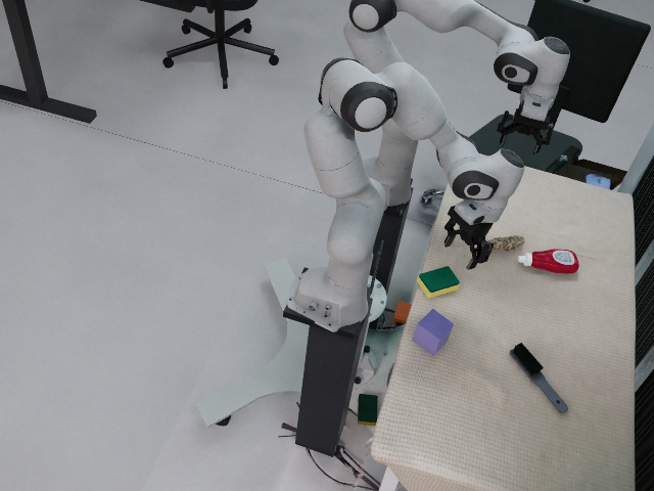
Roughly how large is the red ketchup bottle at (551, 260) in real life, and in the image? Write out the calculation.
Real size ≈ 13.6 cm
Opposite edges: (532, 258), (578, 263)
Apparent size = √((578 − 532)² + (263 − 258)²) = 46 px
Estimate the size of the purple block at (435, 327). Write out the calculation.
Real size ≈ 10.2 cm
Opposite edges: (421, 346), (444, 316)
Apparent size = √((444 − 421)² + (346 − 316)²) = 38 px
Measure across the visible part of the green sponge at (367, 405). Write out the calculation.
Real size ≈ 10.6 cm
Opposite edges: (367, 394), (367, 425)
Apparent size = 425 − 394 = 31 px
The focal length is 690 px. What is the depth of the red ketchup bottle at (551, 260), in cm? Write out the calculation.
Distance from the camera = focal length × real size ÷ apparent size = 690 × 13.6 ÷ 46 = 204.0 cm
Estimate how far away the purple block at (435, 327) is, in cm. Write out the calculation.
Distance from the camera = focal length × real size ÷ apparent size = 690 × 10.2 ÷ 38 = 185.2 cm
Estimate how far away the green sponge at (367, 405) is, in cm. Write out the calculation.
Distance from the camera = focal length × real size ÷ apparent size = 690 × 10.6 ÷ 31 = 235.9 cm
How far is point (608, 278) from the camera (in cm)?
209.2
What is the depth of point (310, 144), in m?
1.487
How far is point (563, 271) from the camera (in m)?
2.066
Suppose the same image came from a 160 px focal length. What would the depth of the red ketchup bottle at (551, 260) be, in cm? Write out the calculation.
Distance from the camera = focal length × real size ÷ apparent size = 160 × 13.6 ÷ 46 = 47.3 cm
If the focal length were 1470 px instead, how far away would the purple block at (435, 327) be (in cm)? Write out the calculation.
Distance from the camera = focal length × real size ÷ apparent size = 1470 × 10.2 ÷ 38 = 394.6 cm
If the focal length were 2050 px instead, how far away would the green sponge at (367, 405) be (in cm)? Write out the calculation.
Distance from the camera = focal length × real size ÷ apparent size = 2050 × 10.6 ÷ 31 = 701.0 cm
